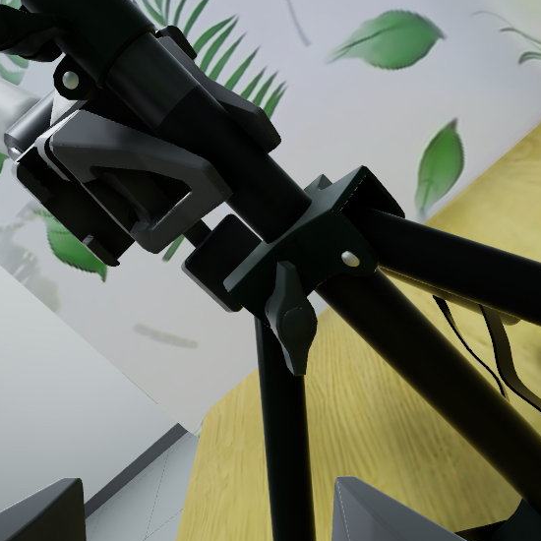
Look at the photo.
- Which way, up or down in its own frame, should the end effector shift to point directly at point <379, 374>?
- down
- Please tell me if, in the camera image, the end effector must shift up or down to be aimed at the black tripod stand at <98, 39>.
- up
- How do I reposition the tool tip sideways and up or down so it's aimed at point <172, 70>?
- left 1.3 cm; up 7.8 cm
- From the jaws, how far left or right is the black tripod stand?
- left 3.5 cm
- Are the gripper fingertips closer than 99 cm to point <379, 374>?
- yes
